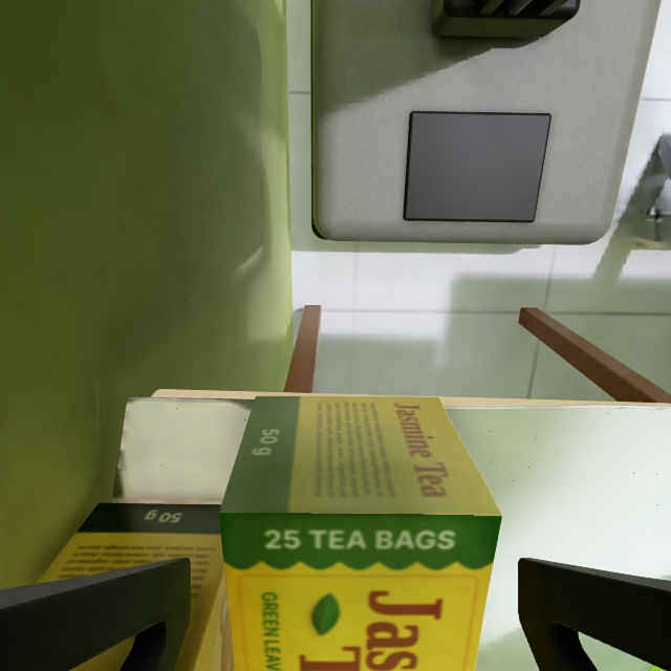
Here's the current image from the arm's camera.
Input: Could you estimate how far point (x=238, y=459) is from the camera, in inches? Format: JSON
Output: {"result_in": 4.3}
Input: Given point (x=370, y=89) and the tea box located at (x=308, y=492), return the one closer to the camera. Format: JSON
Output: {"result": "tea box located at (x=308, y=492)"}
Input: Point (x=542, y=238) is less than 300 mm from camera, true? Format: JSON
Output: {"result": false}
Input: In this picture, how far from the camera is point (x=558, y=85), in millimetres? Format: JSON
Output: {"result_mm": 609}
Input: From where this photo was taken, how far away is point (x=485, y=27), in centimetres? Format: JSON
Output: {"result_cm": 55.2}
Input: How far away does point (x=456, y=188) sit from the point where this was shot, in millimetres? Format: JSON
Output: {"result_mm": 648}
